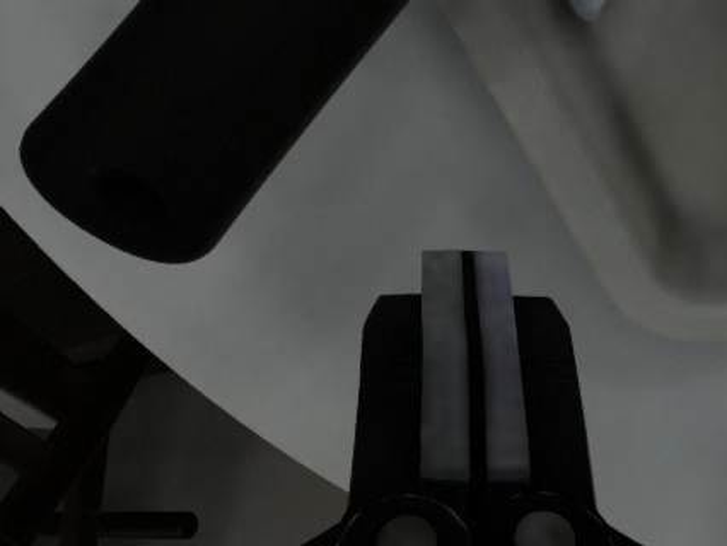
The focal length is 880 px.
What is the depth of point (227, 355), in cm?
29.3
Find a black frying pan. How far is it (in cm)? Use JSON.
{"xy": [176, 89], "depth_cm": 12.0}
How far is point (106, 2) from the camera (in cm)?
21.0
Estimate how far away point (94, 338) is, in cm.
137.8
